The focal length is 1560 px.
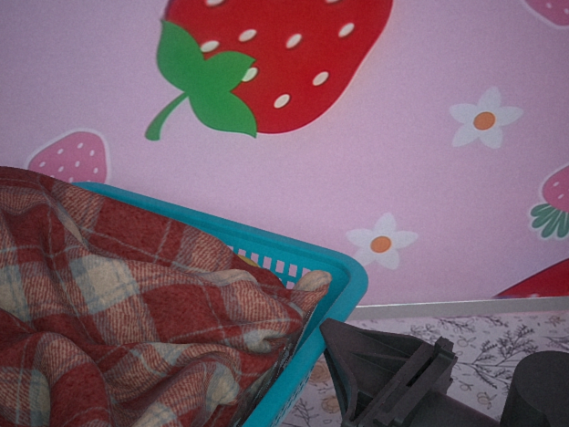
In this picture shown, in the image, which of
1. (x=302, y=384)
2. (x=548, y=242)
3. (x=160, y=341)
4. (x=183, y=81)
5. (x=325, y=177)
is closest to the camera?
(x=160, y=341)

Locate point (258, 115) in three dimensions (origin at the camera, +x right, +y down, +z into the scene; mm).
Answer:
(-21, -80, 1273)

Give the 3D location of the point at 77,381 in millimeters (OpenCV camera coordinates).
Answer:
(-125, 101, 940)

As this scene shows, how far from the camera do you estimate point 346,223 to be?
135.9 cm

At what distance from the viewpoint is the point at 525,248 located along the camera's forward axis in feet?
4.63

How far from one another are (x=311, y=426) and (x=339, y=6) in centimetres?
33.9

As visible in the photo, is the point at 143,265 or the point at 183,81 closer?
the point at 143,265

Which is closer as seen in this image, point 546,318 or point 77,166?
point 77,166

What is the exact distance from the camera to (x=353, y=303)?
110.3 cm

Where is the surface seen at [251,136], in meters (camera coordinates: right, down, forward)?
(-0.027, -0.063, 1.285)

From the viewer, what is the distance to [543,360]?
0.94 m

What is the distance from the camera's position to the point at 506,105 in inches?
51.54

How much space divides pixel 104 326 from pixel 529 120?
46.9cm

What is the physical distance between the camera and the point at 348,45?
124.5 cm

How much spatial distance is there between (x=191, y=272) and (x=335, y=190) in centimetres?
25.5

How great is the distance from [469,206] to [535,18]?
192 millimetres

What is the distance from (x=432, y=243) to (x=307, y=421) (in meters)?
0.22

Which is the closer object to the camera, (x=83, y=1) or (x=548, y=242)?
(x=83, y=1)

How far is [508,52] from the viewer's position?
4.185 ft

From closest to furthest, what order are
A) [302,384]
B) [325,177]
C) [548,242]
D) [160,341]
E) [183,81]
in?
[160,341]
[302,384]
[183,81]
[325,177]
[548,242]

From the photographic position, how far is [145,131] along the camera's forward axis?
1264mm

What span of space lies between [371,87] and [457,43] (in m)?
0.08

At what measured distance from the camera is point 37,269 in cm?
99.9
